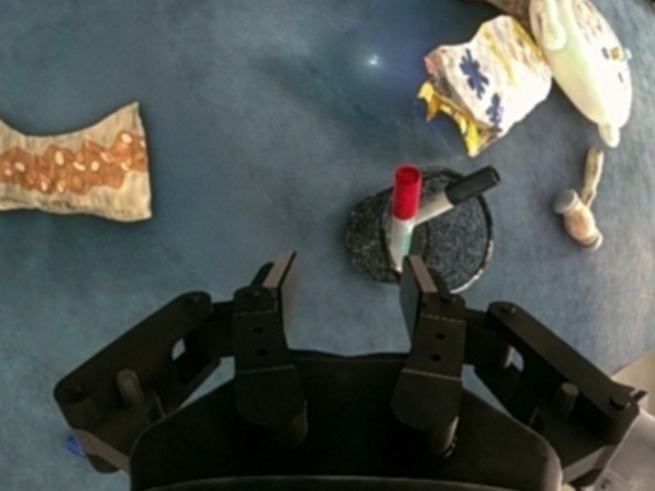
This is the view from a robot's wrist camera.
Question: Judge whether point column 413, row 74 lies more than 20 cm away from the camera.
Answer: yep

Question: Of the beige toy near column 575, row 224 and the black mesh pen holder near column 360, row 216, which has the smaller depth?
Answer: Pretty sure it's the black mesh pen holder.

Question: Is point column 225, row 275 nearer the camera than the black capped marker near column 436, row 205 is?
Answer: nope

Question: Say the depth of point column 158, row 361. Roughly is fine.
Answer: The camera is 9 cm from point column 158, row 361.

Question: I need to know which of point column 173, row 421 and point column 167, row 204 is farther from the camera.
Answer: Point column 167, row 204 is more distant.

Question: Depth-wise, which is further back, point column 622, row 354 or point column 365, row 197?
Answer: That's point column 622, row 354.

